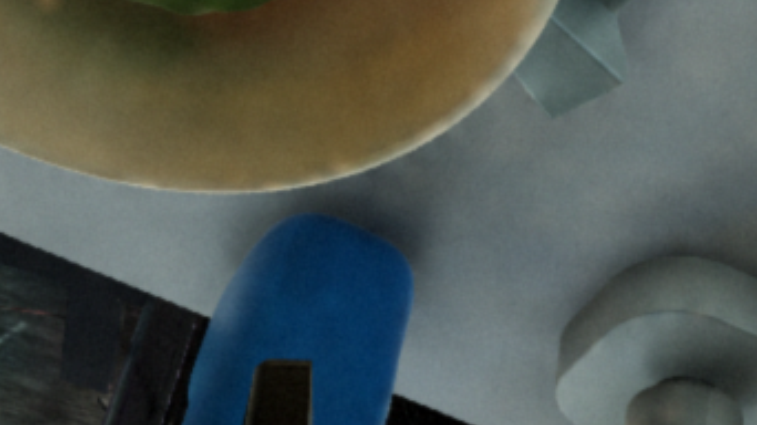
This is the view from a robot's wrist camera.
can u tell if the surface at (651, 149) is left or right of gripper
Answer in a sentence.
Aligning the TCP with the surface at (651, 149) requires a shift to the right.

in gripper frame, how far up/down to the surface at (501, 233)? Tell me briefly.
Go 0.039 metres down.

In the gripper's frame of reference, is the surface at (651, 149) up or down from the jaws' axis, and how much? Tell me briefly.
Move 0.011 metres down.

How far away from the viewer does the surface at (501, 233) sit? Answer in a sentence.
Relative to the camera, the surface at (501, 233) sits at a depth of 0.353 metres.

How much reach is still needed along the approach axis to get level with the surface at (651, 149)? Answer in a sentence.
The approach depth from the fingertips to the surface at (651, 149) is about 0.158 metres.

